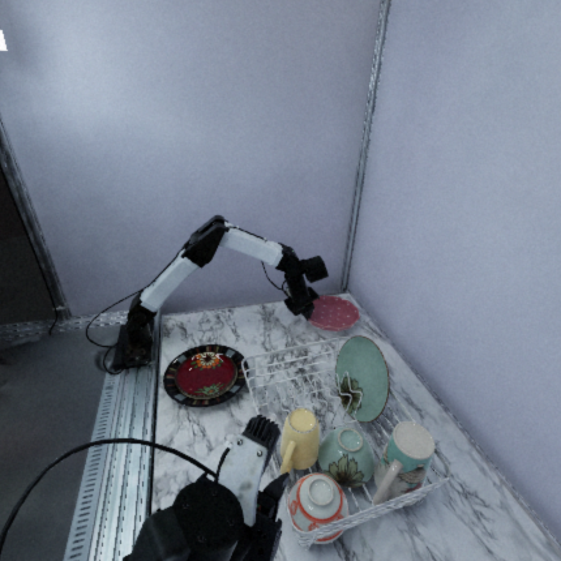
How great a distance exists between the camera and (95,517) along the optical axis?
0.632 m

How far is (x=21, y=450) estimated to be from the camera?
0.742 m

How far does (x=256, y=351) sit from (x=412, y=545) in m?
0.588

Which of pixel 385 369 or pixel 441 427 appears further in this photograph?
pixel 441 427

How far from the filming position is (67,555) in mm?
582

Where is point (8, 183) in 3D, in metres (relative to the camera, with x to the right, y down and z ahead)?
(-0.718, -0.254, 0.902)

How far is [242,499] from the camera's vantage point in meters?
0.333

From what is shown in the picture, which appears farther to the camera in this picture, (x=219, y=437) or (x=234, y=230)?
(x=234, y=230)

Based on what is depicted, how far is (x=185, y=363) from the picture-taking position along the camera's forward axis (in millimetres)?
941

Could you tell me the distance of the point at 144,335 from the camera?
3.246ft

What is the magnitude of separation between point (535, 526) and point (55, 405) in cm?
108.3

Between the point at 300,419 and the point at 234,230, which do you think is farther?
the point at 234,230

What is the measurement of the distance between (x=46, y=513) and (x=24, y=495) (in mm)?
498

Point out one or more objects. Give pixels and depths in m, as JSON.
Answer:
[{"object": "dark red plate", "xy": [209, 364], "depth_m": 0.952}, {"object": "black rimmed plate", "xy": [201, 402], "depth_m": 0.826}, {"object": "green patterned container", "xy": [346, 465], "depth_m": 0.649}, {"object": "yellow mug", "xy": [300, 431], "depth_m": 0.642}, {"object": "pink scalloped plate", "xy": [347, 313], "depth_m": 1.179}]

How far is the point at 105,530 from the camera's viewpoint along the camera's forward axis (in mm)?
614

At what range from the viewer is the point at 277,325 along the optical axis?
113.7 cm

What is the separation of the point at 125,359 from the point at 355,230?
887 millimetres

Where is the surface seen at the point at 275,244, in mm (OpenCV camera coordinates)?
(-8, -98, 955)
